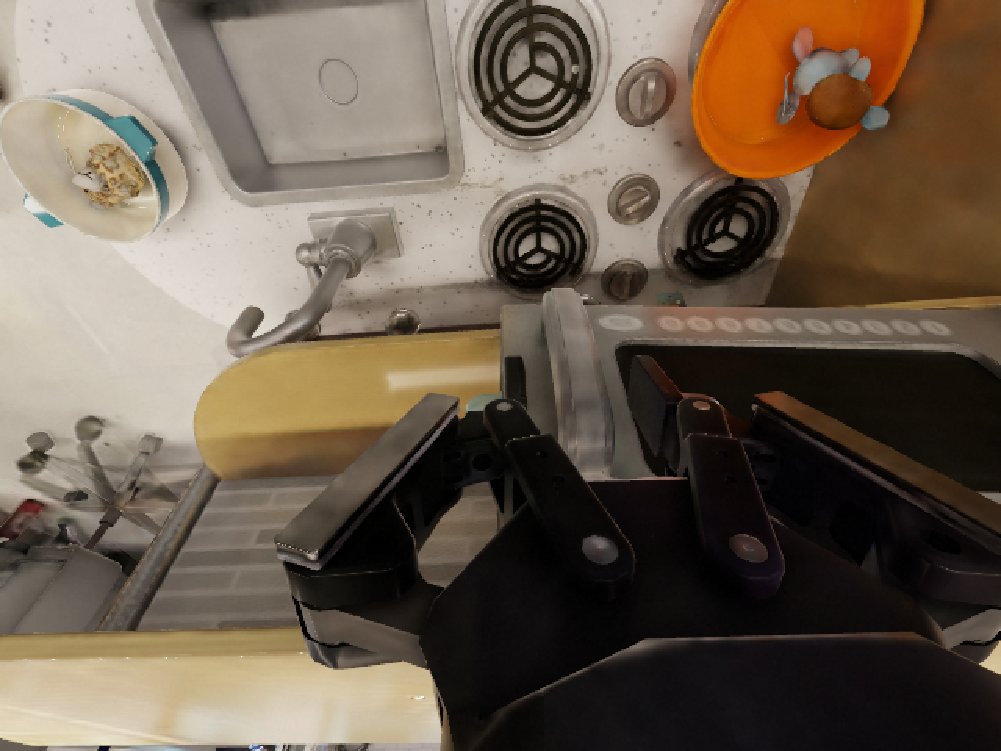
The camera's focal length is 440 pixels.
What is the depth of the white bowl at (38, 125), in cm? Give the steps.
True size ≈ 13.1 cm
Opposite edges: (93, 90), (93, 237)
Size in the image = 237 − 90 = 147 px
Distance = focal length × true size ÷ size in the image = 440 × 13.1 ÷ 147 = 39.2 cm
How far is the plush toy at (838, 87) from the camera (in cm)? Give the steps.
True size ≈ 6.7 cm
Opposite edges: (829, 129), (848, 48)
Size in the image = √((848 − 829)² + (129 − 48)²) = 83 px
Distance = focal length × true size ÷ size in the image = 440 × 6.7 ÷ 83 = 35.5 cm
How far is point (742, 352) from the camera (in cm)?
23.7
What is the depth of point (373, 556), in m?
0.08
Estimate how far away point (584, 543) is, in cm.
7.4
